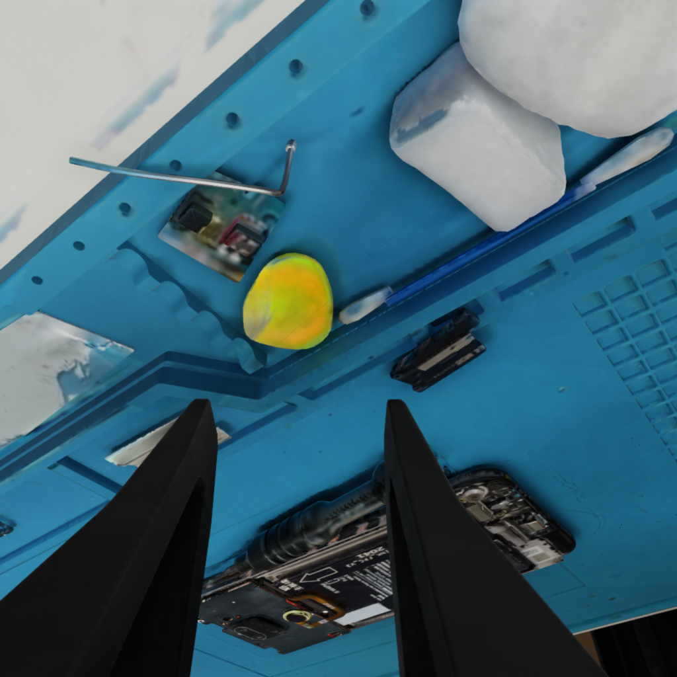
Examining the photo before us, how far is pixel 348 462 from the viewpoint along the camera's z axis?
0.201 meters

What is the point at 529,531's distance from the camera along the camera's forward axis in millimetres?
219

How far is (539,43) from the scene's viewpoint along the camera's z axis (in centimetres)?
8.7

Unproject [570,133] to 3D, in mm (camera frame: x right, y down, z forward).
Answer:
(47, -41, 123)

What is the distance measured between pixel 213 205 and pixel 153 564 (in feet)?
0.241

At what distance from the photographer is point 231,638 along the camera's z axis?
0.305 meters

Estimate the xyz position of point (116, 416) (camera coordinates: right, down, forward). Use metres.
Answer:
(-0.061, 0.022, 0.167)

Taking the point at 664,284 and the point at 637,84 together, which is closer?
the point at 637,84

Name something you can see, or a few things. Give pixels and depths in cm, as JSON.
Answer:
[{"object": "small black phone module", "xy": [456, 344], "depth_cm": 15.3}, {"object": "yellow pry pick", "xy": [293, 291], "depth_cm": 14.5}, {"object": "dark grey screwdriver", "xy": [325, 529], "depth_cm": 20.4}, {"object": "hex key", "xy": [291, 143], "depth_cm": 12.1}, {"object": "blue cotton swab", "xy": [648, 141], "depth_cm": 11.6}, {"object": "disassembled smartphone", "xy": [260, 627], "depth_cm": 26.8}]

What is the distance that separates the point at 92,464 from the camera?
19.9 centimetres

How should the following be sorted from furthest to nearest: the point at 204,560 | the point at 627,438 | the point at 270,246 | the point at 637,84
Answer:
the point at 627,438 → the point at 270,246 → the point at 204,560 → the point at 637,84

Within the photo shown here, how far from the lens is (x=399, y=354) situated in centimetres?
16.1

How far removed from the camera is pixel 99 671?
0.071 meters

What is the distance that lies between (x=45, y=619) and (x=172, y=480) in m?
0.029

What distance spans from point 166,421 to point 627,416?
5.55 inches

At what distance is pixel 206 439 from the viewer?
4.65 inches

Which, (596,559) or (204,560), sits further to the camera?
(596,559)

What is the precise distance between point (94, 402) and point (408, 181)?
0.359ft
